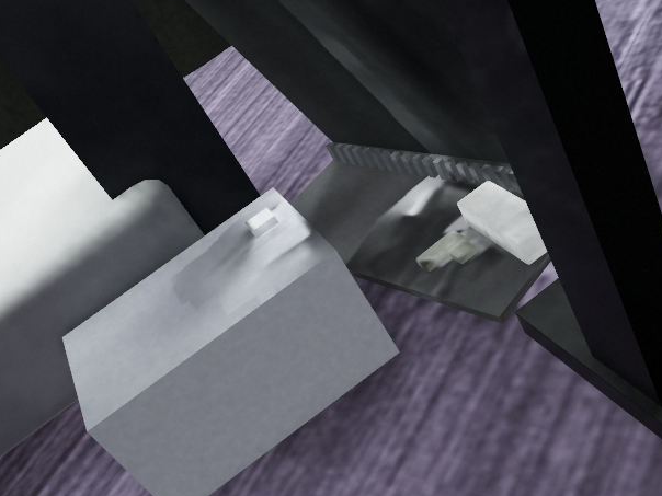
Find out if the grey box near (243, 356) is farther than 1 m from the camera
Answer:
no
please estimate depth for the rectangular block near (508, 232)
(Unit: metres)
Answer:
~0.858 m
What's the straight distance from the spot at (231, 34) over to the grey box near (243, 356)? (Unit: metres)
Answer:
~0.442 m
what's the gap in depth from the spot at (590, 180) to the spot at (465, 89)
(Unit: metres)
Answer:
~0.338 m
